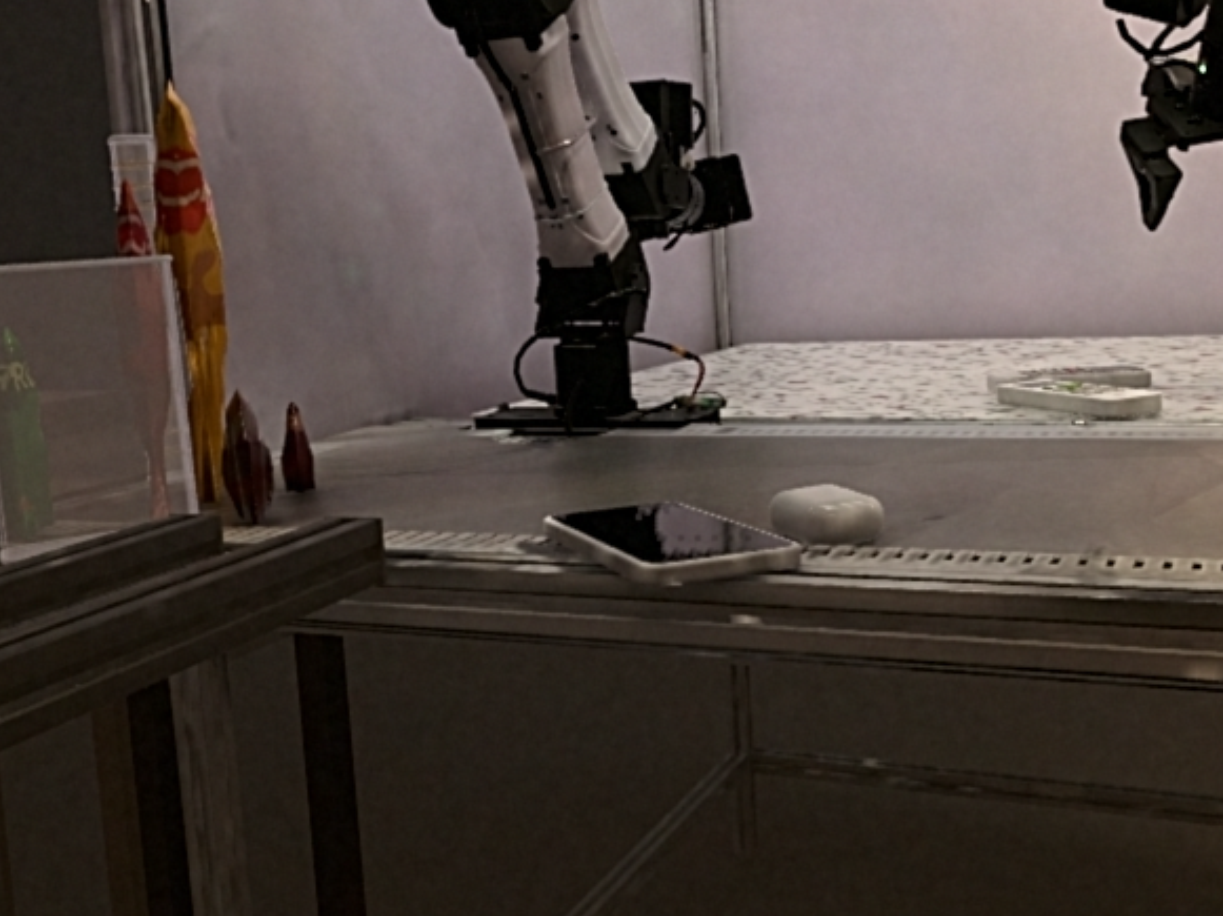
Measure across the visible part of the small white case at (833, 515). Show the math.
Physical span ≈ 5.8 cm
Opposite edges: (768, 515), (883, 515)
Apparent span = 883 − 768 = 115 px
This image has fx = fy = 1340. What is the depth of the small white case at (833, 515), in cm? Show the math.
Depth = focal length × physical span / apparent span = 1340 × 5.8 / 115 = 67.6 cm
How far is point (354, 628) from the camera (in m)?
0.680
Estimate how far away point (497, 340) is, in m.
1.368
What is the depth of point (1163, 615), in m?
0.488
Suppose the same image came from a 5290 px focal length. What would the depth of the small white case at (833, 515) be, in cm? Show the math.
Depth = focal length × physical span / apparent span = 5290 × 5.8 / 115 = 266.8 cm
